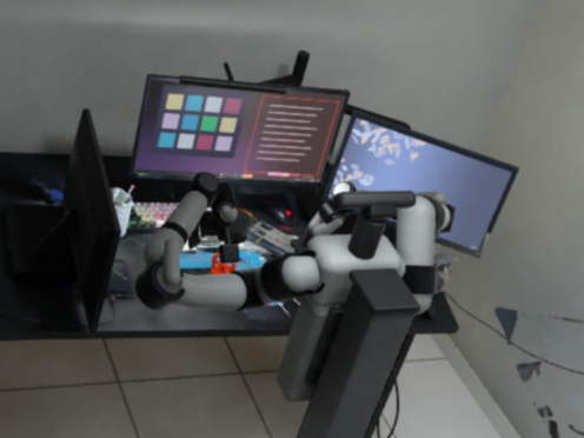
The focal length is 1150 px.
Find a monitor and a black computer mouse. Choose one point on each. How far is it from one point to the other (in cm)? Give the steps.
Monitor: pixel (91, 259), depth: about 266.3 cm
Black computer mouse: pixel (285, 220), depth: about 330.5 cm
Difference across the image: about 51.0 cm
Depth difference = 330.5 - 266.3 = 64.2 cm
Distance = sqrt(difference across the image^2 + depth difference^2) = sqrt(51.0^2 + 64.2^2) = 82.0 cm
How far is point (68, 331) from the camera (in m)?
2.774
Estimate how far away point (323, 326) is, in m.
2.488
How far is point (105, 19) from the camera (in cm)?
314.9
